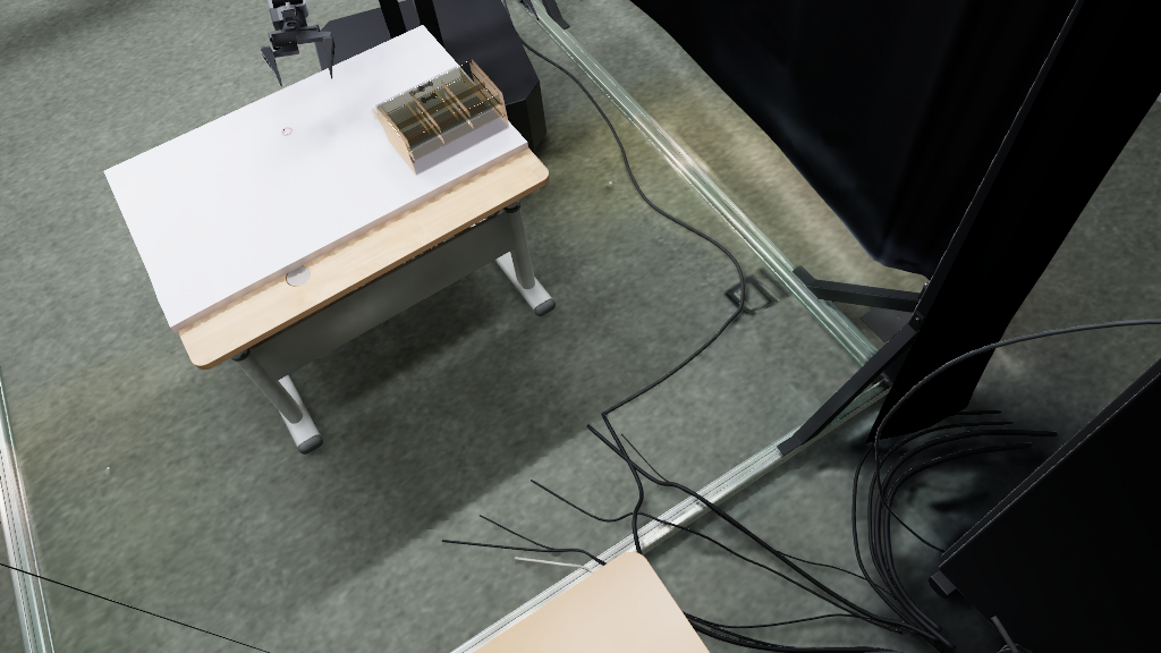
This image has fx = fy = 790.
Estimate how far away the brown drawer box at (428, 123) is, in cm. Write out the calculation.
True span ≈ 26.4 cm
Edges: (390, 143), (498, 89)
Span in the image = √((498 − 390)² + (143 − 89)²) = 121 px
Depth = focal length × true span ÷ span in the image = 790 × 26.4 ÷ 121 = 172.4 cm
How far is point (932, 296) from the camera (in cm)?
167.0
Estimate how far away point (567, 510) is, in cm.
189.0
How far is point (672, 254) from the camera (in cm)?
226.9
